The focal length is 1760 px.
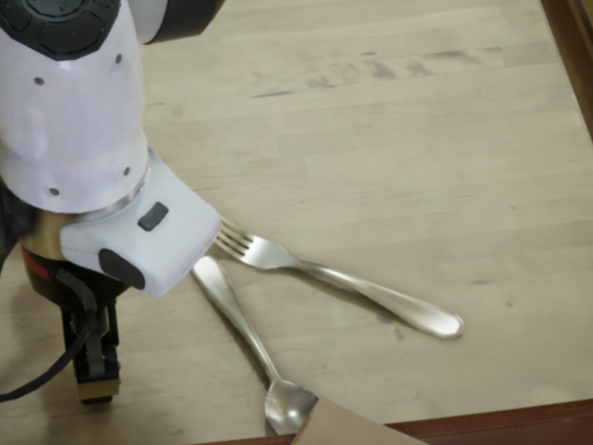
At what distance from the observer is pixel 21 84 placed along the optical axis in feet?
3.065

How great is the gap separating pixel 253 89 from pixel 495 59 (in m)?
0.199

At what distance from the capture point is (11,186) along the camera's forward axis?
3.321 feet

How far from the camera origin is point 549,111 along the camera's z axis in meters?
1.389

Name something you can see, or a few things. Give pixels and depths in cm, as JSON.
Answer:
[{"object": "silver fork", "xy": [256, 256], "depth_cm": 128.5}, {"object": "silver spoon", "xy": [281, 401], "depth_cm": 120.2}]

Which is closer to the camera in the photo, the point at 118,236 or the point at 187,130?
the point at 118,236

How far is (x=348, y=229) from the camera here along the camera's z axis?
1307mm

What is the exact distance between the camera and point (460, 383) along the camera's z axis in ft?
4.009

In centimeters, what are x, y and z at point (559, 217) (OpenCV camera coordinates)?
(19.7, -0.4, 132.0)

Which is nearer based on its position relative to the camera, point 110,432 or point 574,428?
point 574,428

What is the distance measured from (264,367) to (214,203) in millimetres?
161

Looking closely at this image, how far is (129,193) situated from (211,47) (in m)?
0.422

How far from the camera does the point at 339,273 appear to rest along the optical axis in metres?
1.264

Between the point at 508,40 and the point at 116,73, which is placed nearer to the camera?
the point at 116,73

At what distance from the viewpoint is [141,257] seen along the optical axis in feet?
3.323

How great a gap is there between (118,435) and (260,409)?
98 millimetres

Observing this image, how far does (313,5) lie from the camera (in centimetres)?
145.8

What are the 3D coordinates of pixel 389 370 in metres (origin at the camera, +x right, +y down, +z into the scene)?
(0.065, 0.103, 1.227)
